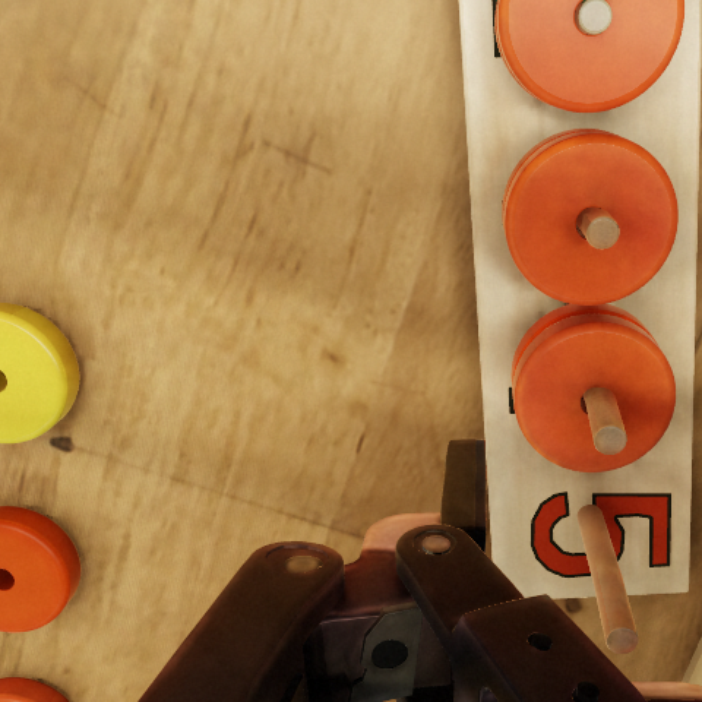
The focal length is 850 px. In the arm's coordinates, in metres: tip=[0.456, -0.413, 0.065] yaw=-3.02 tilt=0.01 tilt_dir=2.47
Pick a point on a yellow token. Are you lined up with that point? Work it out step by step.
Yellow token: at (25, 411)
Going straight down, the gripper lands at: (606, 426)
Offset right in the picture ~ -0.146 m
Offset up in the picture ~ -0.009 m
Picture right, in the arm's axes = (cos(yaw), sin(yaw)) = (cos(-3.02), sin(-3.02)) = (-0.993, -0.121)
Picture up, in the arm's axes = (-sin(yaw), cos(yaw)) = (0.121, -0.993)
Move = offset right * picture right + offset up * picture up = -0.146 * (-0.993, -0.121) + (-0.009) * (0.121, -0.993) = (0.144, 0.027) m
New position = tip + move = (0.456, -0.413) + (0.144, 0.027) = (0.600, -0.386) m
Distance to move = sqrt(0.144**2 + 0.027**2) = 0.147 m
Lined up (within 0.02 m)? 0.147 >= 0.02, so no
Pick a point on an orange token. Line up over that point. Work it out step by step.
Orange token: at (549, 361)
Going straight down, the gripper lands at: (606, 426)
Offset right in the picture ~ -0.014 m
Offset up in the picture ~ 0.015 m
Picture right, in the arm's axes = (cos(yaw), sin(yaw)) = (cos(-3.02), sin(-3.02)) = (-0.993, -0.121)
Picture up, in the arm's axes = (-sin(yaw), cos(yaw)) = (0.121, -0.993)
Move = offset right * picture right + offset up * picture up = -0.014 * (-0.993, -0.121) + 0.015 * (0.121, -0.993) = (0.016, -0.013) m
New position = tip + move = (0.456, -0.413) + (0.016, -0.013) = (0.472, -0.426) m
Distance to move = sqrt(0.016**2 + (-0.013)**2) = 0.021 m
Lined up before the move (within 0.02 m)? 0.021 >= 0.02, so no
